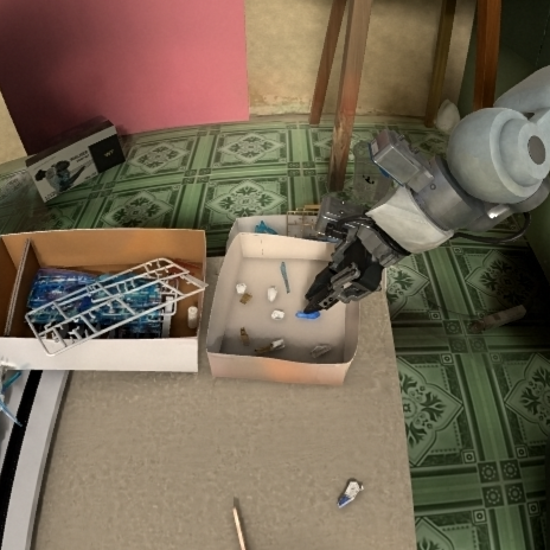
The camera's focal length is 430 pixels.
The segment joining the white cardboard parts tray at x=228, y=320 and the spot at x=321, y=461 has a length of 233 mm.
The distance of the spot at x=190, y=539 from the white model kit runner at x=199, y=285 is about 299 mm.
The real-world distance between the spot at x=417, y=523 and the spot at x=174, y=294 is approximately 521 mm.
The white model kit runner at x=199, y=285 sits 527 mm from the camera.
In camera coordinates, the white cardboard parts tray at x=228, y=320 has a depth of 577 mm.
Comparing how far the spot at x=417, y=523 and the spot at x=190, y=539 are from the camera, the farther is the spot at x=417, y=523.
